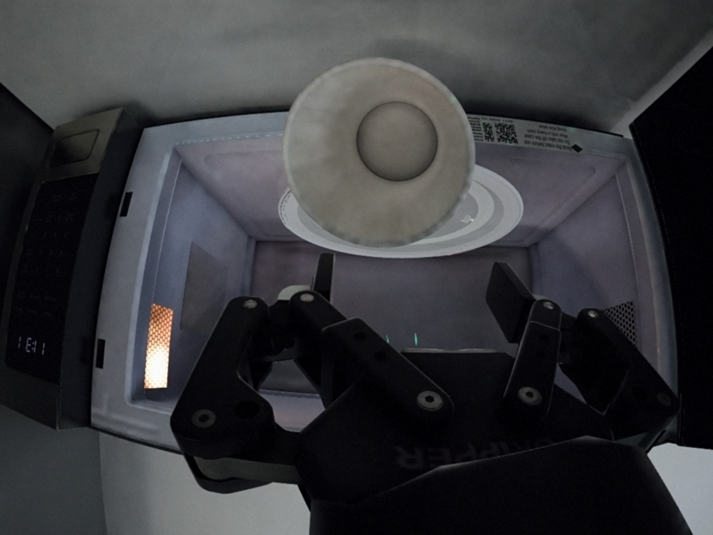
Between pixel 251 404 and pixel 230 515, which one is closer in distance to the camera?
pixel 251 404

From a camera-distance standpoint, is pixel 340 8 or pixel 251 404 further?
pixel 340 8

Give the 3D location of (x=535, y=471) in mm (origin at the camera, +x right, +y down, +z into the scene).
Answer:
(23, 27, 38)

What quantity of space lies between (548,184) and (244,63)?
31.4cm

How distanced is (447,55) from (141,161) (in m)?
0.281

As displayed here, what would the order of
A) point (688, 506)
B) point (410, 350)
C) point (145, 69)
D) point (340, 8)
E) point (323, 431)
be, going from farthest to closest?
point (688, 506)
point (145, 69)
point (340, 8)
point (410, 350)
point (323, 431)

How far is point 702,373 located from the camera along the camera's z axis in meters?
0.166

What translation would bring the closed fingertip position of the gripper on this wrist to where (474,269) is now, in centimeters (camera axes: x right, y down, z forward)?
(15.1, 0.4, 34.8)

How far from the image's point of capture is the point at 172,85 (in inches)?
10.57

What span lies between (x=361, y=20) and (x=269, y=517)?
0.659 meters

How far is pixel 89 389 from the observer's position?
9.05 inches

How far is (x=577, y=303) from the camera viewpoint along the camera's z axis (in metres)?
0.370

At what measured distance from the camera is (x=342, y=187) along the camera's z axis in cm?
21.1

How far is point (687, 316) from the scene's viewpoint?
18.8cm

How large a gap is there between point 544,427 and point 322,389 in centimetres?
6.7

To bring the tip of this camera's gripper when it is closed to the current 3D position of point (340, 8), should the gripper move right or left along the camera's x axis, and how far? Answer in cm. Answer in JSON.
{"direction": "left", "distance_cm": 3.7}

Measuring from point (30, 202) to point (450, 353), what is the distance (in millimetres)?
377

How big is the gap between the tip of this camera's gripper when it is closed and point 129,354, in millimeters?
224

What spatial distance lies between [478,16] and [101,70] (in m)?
0.316

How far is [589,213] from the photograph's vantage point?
1.131ft

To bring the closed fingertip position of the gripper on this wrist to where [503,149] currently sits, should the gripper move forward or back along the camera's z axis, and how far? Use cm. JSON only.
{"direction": "forward", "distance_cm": 10.7}

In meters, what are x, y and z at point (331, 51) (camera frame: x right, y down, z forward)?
(-0.019, -0.166, 0.242)

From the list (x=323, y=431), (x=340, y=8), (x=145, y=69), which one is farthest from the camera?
(x=145, y=69)

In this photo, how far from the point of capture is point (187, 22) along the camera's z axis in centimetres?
20.3

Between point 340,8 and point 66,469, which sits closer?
point 340,8

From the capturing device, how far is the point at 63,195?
0.240 meters

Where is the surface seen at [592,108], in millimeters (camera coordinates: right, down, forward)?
(223, -150, 267)
